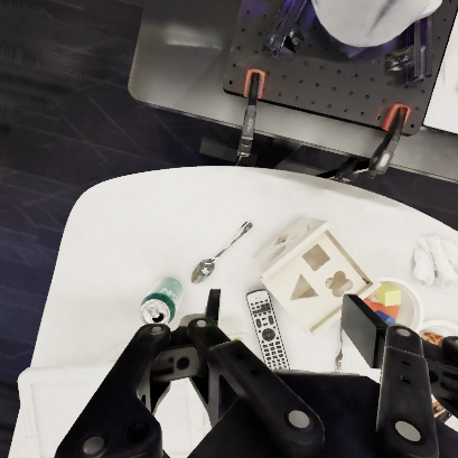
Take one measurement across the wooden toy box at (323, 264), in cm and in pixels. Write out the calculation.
Actual span ~ 14.7 cm
Endpoints: (279, 302), (348, 244)
Span in pixels = sqrt((348 - 279)**2 + (302 - 244)**2) = 90 px
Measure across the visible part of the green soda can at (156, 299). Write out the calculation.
Actual span ~ 6.2 cm
Endpoints: (146, 295), (177, 308)
Span in pixels = sqrt((177 - 146)**2 + (308 - 295)**2) = 34 px
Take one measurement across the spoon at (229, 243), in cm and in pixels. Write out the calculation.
Actual span ~ 17.8 cm
Endpoints: (191, 282), (250, 223)
Span in pixels = sqrt((250 - 191)**2 + (282 - 223)**2) = 83 px
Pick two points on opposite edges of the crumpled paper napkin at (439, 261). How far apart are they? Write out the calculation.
Actual span ~ 10.4 cm
Endpoints: (439, 237), (439, 286)
Span in pixels = 286 - 237 = 49 px
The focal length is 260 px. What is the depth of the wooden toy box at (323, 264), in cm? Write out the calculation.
Depth = focal length * actual span / span in pixels = 260 * 14.7 / 90 = 42.5 cm
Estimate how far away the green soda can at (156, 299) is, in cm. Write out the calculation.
Depth = focal length * actual span / span in pixels = 260 * 6.2 / 34 = 47.4 cm
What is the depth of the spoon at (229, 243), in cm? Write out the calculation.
Depth = focal length * actual span / span in pixels = 260 * 17.8 / 83 = 55.8 cm
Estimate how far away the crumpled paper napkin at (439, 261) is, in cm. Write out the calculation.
Depth = focal length * actual span / span in pixels = 260 * 10.4 / 49 = 55.2 cm
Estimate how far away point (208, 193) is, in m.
0.562
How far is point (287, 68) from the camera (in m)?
0.389
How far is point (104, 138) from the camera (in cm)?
129.9
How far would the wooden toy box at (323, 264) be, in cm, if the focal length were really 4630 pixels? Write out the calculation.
Depth = focal length * actual span / span in pixels = 4630 * 14.7 / 90 = 756.2 cm
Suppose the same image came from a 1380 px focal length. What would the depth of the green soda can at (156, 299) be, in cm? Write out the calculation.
Depth = focal length * actual span / span in pixels = 1380 * 6.2 / 34 = 251.6 cm
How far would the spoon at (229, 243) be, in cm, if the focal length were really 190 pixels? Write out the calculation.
Depth = focal length * actual span / span in pixels = 190 * 17.8 / 83 = 40.7 cm
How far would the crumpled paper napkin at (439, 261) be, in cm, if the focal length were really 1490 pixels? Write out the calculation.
Depth = focal length * actual span / span in pixels = 1490 * 10.4 / 49 = 316.2 cm
